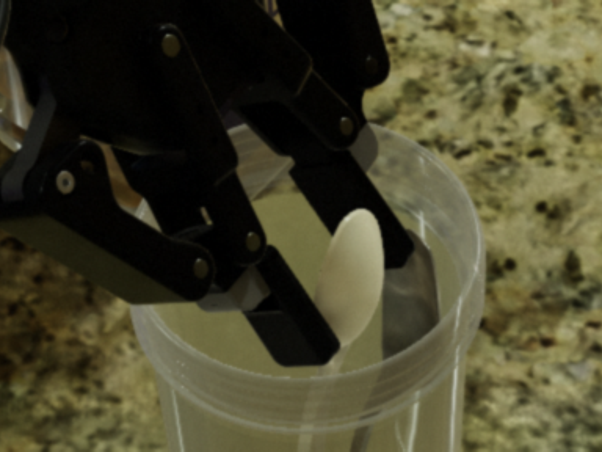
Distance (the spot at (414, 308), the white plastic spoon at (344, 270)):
7.7 cm.
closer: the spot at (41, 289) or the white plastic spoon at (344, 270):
The white plastic spoon at (344, 270).
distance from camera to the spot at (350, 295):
74.3 cm.
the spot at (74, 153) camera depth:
68.4 cm.
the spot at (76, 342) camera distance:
97.5 cm.
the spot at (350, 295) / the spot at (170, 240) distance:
6.3 cm.
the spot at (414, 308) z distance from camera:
81.0 cm.
